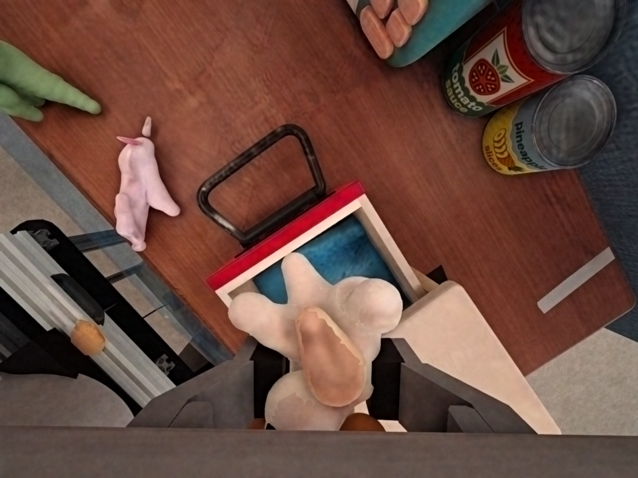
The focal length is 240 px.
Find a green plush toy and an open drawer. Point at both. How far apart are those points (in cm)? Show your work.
Green plush toy: at (30, 79), depth ≈ 16.7 cm
Open drawer: at (228, 284), depth ≈ 14.7 cm
Offset in the image plane ≈ 20.5 cm
Depth offset = 16.7 − 14.7 = 2.0 cm
Total distance = √(offset in the image plane² + depth offset²) = √(20.5² + 2.0²) = 20.6 cm
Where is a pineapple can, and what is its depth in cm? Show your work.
Location: (541, 139)
Edge pixels: (532, 93), (568, 168)
Span in pixels = √((568 − 532)² + (168 − 93)²) = 83 px
Physical span ≈ 6.4 cm
Distance from the camera = focal length × physical span ÷ span in pixels = 240 × 6.4 ÷ 83 = 18.5 cm
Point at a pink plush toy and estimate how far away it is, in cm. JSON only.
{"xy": [131, 200], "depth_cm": 19.7}
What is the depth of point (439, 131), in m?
0.219
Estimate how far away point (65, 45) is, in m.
0.191
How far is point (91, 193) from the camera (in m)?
0.212
